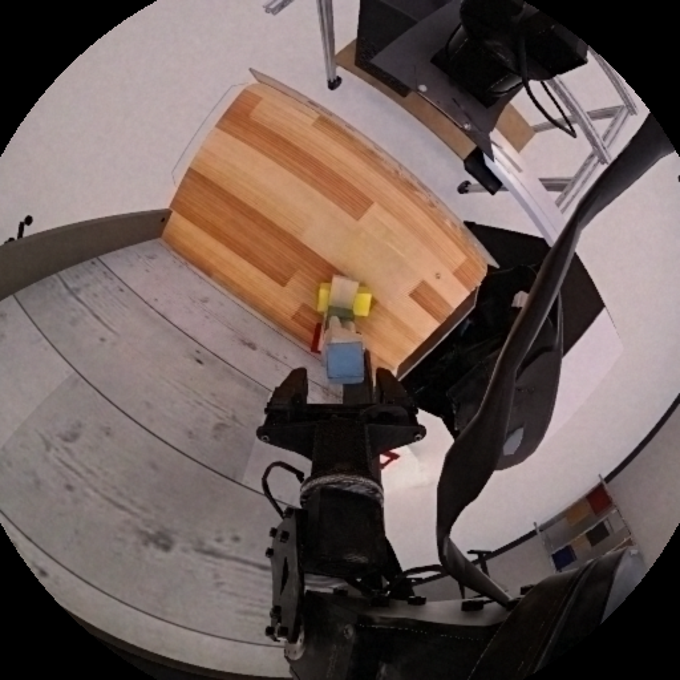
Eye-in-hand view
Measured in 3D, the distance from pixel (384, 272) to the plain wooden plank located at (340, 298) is 7.1 cm.
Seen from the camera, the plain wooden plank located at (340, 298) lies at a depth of 28.3 cm.
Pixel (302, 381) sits 18.2 cm from the camera.
